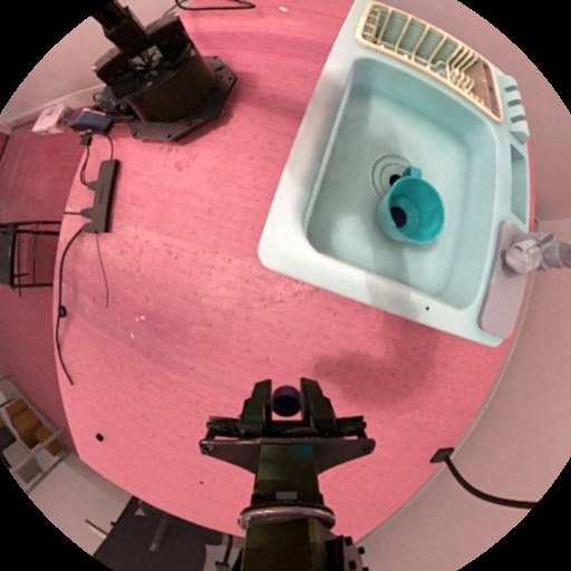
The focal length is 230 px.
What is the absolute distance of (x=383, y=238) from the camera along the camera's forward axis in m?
0.220

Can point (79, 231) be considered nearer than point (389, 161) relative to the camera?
No

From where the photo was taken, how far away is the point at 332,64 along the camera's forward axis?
14.2 centimetres

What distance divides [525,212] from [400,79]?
20.6cm

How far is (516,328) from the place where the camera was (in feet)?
2.675

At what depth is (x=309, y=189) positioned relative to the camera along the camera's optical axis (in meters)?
0.158

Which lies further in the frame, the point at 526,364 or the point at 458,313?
the point at 526,364

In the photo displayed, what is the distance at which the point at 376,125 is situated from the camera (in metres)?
0.204

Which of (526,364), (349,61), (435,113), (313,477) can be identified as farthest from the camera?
(526,364)

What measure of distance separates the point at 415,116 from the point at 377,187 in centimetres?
12.3

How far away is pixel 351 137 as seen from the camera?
0.681 feet

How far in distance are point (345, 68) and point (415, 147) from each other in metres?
0.123

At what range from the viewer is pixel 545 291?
655mm

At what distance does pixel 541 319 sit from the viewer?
656 mm

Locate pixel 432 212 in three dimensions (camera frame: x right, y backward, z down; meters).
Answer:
(0.143, -0.185, -0.071)

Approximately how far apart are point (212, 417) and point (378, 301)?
144 mm

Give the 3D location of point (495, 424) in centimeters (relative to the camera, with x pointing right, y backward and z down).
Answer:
(116.9, -71.8, 77.2)
